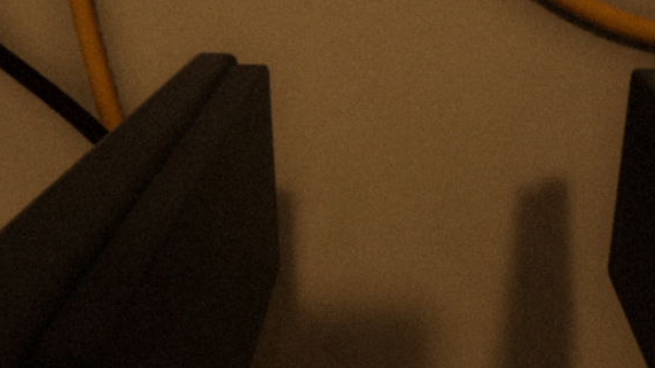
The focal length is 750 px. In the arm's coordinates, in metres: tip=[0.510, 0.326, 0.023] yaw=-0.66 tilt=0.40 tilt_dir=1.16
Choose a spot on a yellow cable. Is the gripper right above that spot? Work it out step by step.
Yellow cable: pixel (85, 10)
Where the gripper would land: (460, 151)
Error right in the image ≈ -0.060 m
Error up in the image ≈ 0.022 m
Image right, in the arm's axes = (cos(yaw), sin(yaw)) = (cos(-0.66), sin(-0.66)) = (0.790, -0.613)
Image up, in the arm's axes = (-sin(yaw), cos(yaw)) = (0.613, 0.790)
Move = error right * image right + error up * image up = -0.060 * (0.790, -0.613) + 0.022 * (0.613, 0.790) = (-0.034, 0.054) m
New position = tip + move = (0.510, 0.326) + (-0.034, 0.054) = (0.476, 0.380) m
Length of the move = sqrt((-0.034)^2 + 0.054^2) = 0.064 m
Lined up (within 0.02 m)? 0.064 >= 0.02, so no
